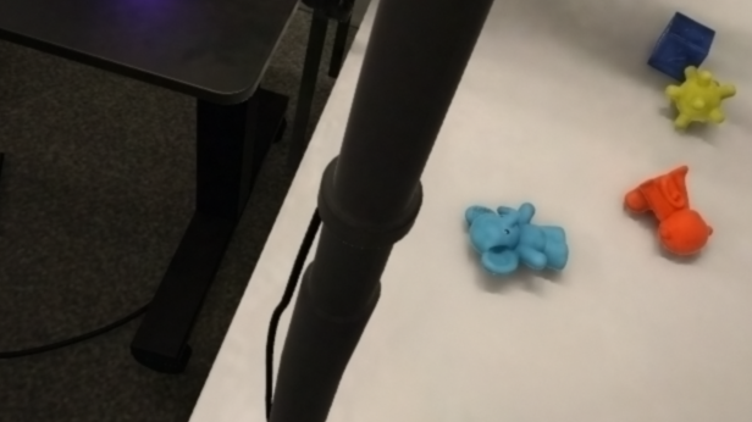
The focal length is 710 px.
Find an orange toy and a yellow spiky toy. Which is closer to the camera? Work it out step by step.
Orange toy: pixel (691, 232), depth ≈ 67.5 cm
Yellow spiky toy: pixel (695, 94), depth ≈ 79.2 cm
Compare the depths: 67.5 < 79.2
Closer to the camera: orange toy
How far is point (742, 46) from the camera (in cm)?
96.8
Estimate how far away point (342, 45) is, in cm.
101.7
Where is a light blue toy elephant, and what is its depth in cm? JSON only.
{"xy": [515, 231], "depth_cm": 62.1}
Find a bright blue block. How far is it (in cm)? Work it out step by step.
Pixel: (678, 42)
Edge pixels: (668, 75), (696, 22)
Apparent size = √((696 − 668)² + (75 − 22)²) = 60 px
True size ≈ 7.4 cm
Distance = focal length × true size / apparent size = 710 × 7.4 / 60 = 87.6 cm
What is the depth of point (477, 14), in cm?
15.4
